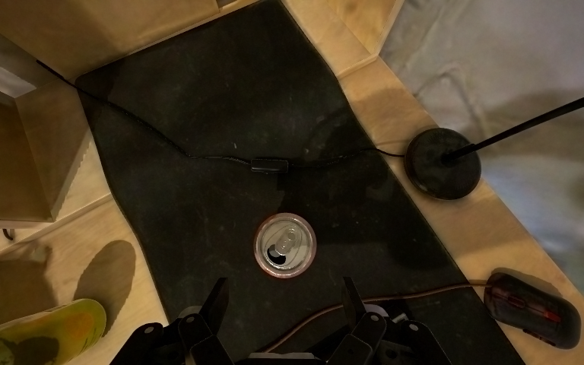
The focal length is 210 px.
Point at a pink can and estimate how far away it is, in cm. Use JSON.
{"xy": [281, 239], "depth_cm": 20.0}
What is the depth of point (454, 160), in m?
0.323
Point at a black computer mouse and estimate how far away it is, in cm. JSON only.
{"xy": [534, 310], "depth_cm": 26.8}
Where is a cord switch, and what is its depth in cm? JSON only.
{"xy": [265, 164], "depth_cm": 32.0}
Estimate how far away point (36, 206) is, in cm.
29.1
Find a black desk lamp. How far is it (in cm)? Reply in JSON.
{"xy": [458, 170], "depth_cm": 32.2}
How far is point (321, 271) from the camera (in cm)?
30.3
